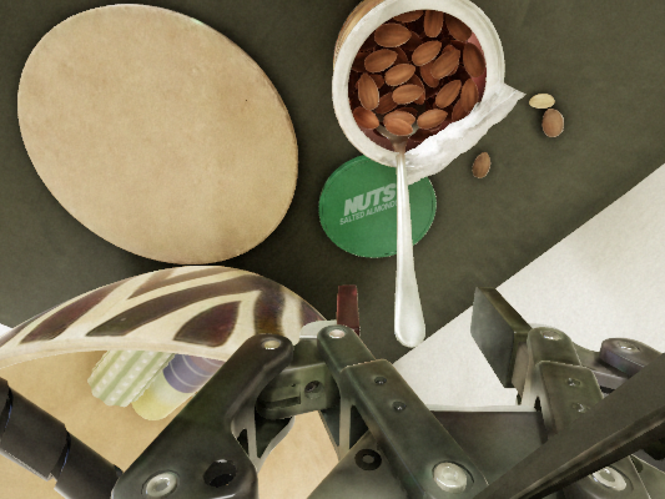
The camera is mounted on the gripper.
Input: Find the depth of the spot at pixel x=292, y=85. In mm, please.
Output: Estimated at 267 millimeters.
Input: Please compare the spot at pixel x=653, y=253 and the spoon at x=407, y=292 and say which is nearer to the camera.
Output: The spoon at x=407, y=292 is the nearer one.
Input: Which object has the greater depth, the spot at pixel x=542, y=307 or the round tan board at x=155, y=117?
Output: Probably the spot at pixel x=542, y=307.
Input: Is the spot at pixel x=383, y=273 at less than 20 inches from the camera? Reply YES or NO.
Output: YES
